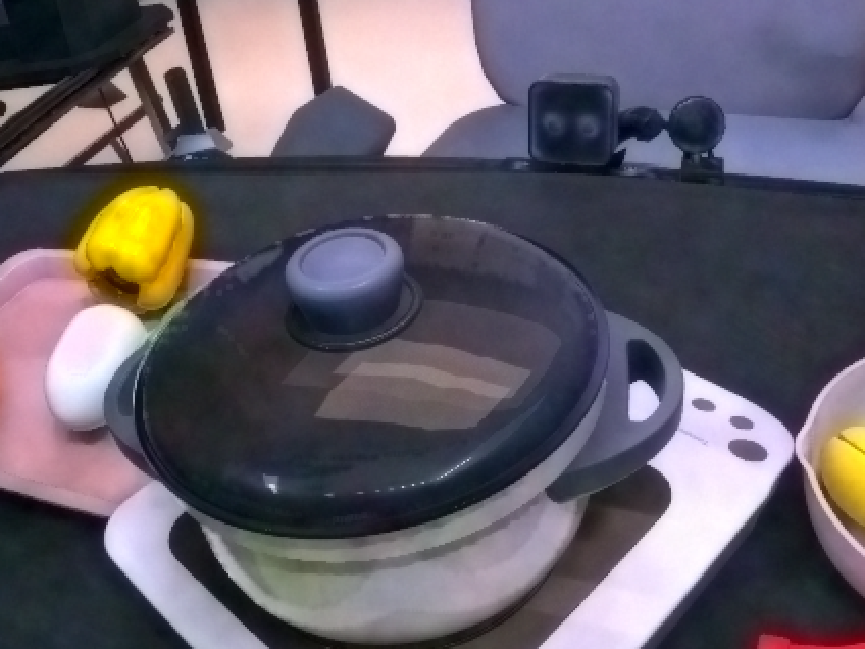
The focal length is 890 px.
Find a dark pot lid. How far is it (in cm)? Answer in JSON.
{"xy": [315, 384], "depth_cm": 18.4}
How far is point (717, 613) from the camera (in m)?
0.259
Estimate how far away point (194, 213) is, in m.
0.465
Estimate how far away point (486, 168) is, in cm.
48.0
